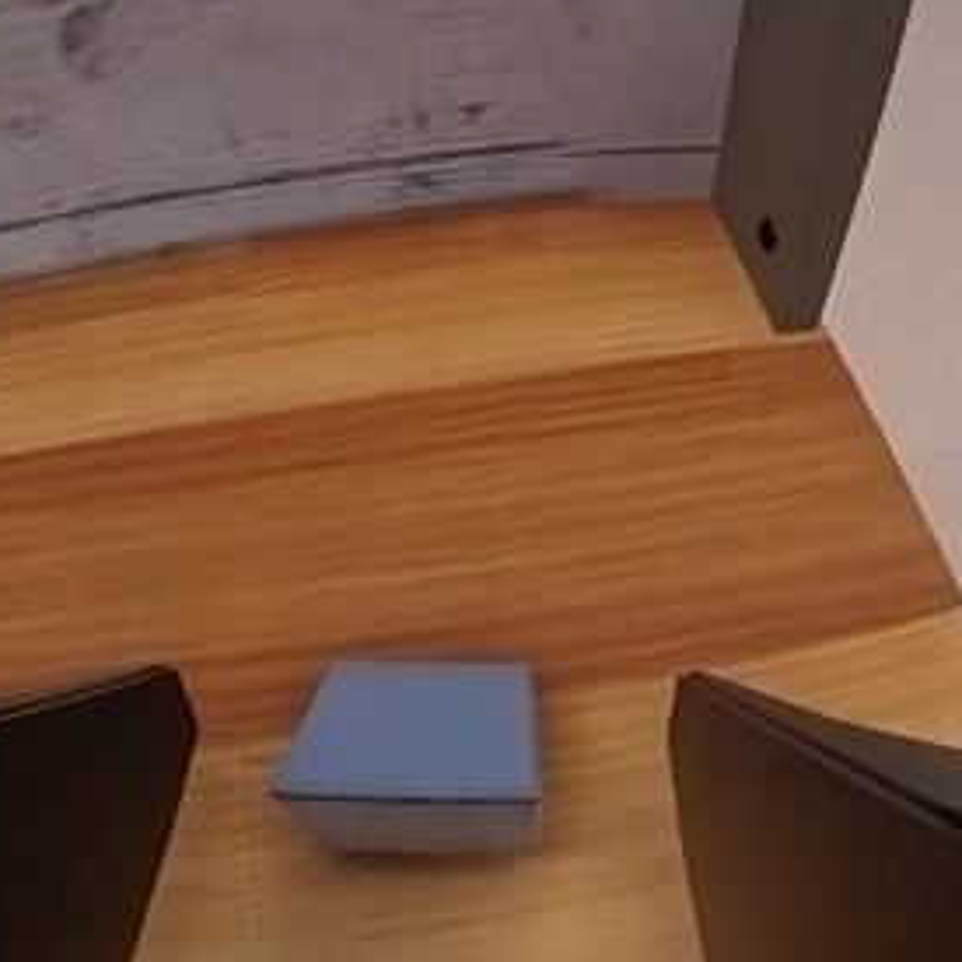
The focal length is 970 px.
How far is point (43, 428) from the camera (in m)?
0.165
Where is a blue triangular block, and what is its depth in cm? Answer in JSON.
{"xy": [467, 729], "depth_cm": 11.4}
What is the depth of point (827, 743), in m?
0.060
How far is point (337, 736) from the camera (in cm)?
11.1
